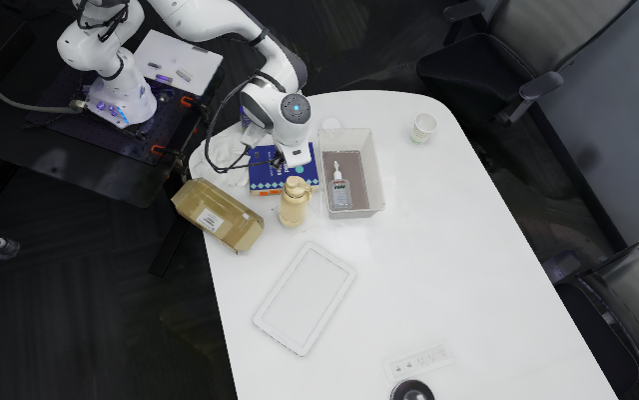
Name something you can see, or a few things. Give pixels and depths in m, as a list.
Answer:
- paper cup (424,129): 1.781 m
- sanitizer bottle (339,189): 1.611 m
- clear plastic container (345,141): 1.691 m
- pale yellow drink bottle (289,204): 1.404 m
- brown cardboard package (225,223): 1.493 m
- white board (153,55): 1.635 m

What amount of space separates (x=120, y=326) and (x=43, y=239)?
0.584 metres

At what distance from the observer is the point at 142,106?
4.724 feet

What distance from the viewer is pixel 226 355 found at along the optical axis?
6.708 feet

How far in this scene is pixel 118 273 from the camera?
84.51 inches

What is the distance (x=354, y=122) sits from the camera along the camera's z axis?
1797 mm

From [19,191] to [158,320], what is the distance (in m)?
0.980

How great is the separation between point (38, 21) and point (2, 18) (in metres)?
0.135

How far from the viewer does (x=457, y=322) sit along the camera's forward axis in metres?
1.495

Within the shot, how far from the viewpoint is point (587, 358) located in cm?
149.3

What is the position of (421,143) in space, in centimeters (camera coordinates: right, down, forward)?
(40.0, -22.0, 177.7)

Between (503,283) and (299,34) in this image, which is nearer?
(503,283)

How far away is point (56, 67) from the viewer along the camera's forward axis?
1.580 m

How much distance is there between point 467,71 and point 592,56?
69.5 centimetres

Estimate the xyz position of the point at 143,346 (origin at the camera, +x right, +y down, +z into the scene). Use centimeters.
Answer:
(-78.3, 65.0, 202.1)

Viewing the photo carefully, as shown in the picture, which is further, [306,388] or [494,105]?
[494,105]

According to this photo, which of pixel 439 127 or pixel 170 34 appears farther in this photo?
pixel 170 34

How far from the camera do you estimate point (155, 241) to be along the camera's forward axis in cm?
223.4
